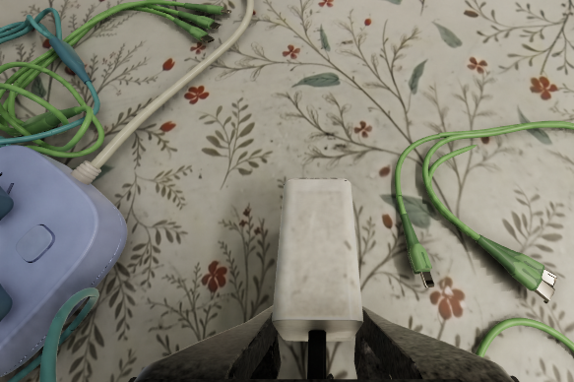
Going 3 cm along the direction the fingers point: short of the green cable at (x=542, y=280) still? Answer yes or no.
no
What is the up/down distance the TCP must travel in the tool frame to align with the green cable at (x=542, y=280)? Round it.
1 cm up
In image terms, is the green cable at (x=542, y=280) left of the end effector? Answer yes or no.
no
